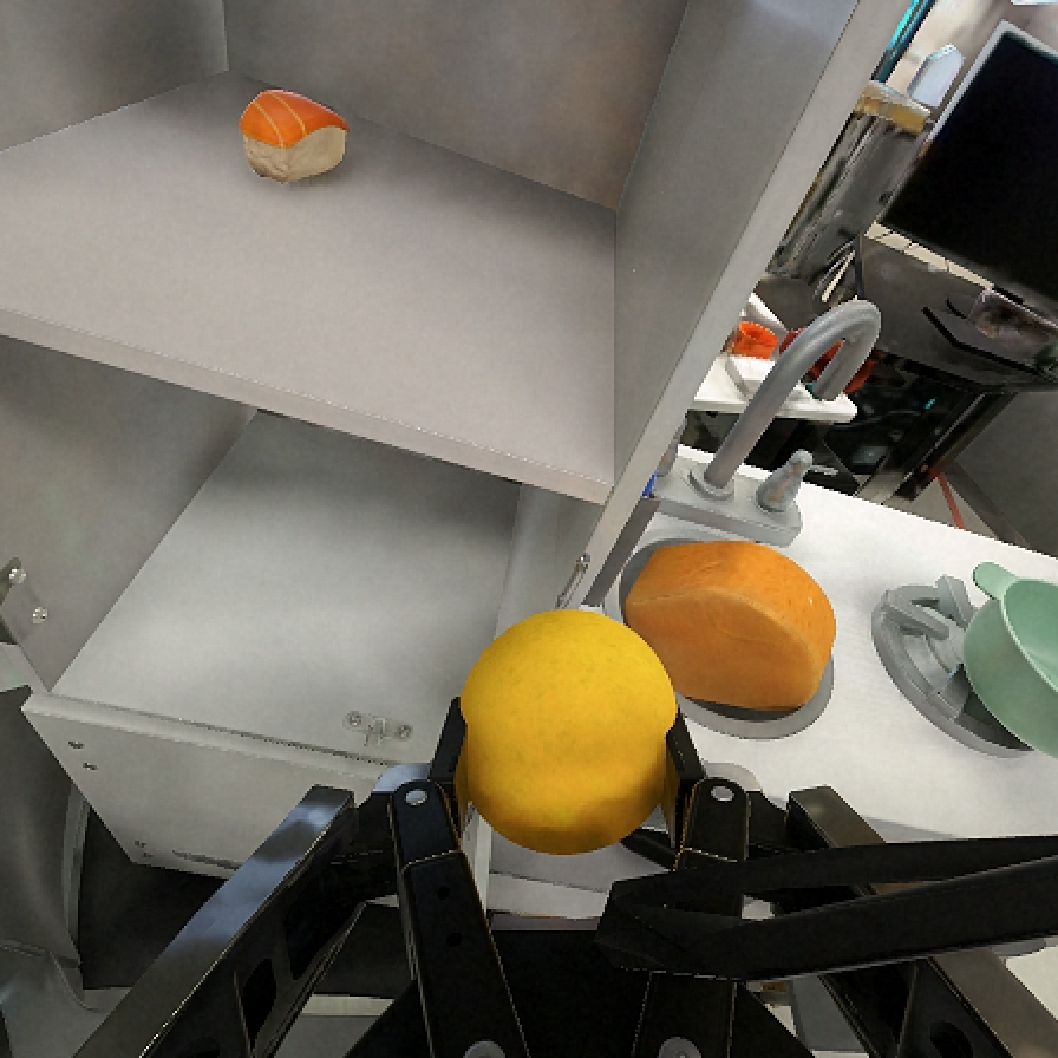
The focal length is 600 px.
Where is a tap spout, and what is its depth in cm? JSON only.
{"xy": [858, 338], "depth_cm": 40.7}
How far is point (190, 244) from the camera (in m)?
0.214
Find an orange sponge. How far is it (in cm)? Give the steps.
Pixel: (726, 624)
Edges: (626, 600), (833, 642)
Apparent size = sqrt((833 - 626)^2 + (642 - 600)^2) = 211 px
Real size: about 12.3 cm
Depth = focal length * real size / apparent size = 600 * 12.3 / 211 = 35.0 cm
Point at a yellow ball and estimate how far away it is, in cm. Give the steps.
Pixel: (565, 733)
Edges: (569, 609), (569, 854)
Apparent size = 854 - 609 = 245 px
Real size: about 6.1 cm
Depth = focal length * real size / apparent size = 600 * 6.1 / 245 = 14.9 cm
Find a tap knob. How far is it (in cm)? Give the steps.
Pixel: (789, 475)
Edges: (758, 504), (812, 465)
Apparent size = sqrt((812 - 758)^2 + (504 - 465)^2) = 67 px
Real size: about 4.7 cm
Depth = focal length * real size / apparent size = 600 * 4.7 / 67 = 42.1 cm
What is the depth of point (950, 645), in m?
0.417
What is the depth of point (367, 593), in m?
0.432
